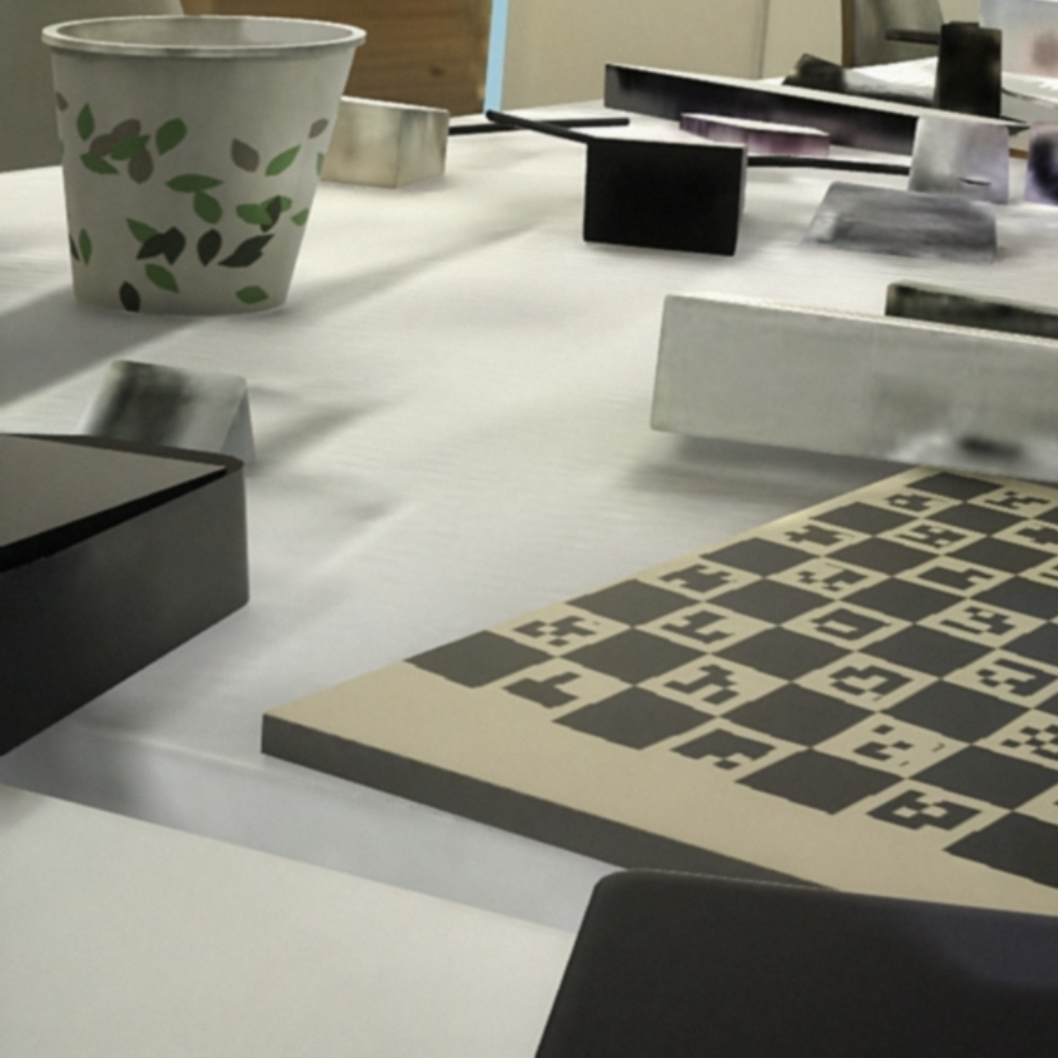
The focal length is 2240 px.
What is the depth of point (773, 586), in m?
0.458
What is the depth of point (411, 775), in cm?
35.3
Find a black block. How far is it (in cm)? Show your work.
Position in the image: (656, 209)
Edge pixels: (584, 190), (744, 200)
Apparent span = sqrt((744 - 584)^2 + (200 - 190)^2) = 160 px
True span: about 6.6 cm
Distance from the camera = focal length * true span / apparent span = 2240 * 6.6 / 160 = 92.4 cm
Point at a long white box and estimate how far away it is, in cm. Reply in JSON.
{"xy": [833, 367], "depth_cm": 57.0}
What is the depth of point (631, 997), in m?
0.226
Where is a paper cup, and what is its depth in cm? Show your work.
Position in the image: (209, 212)
Edge pixels: (62, 166), (323, 166)
Apparent span = 323 - 62 = 261 px
True span: about 8.0 cm
Distance from the camera = focal length * true span / apparent span = 2240 * 8.0 / 261 = 68.7 cm
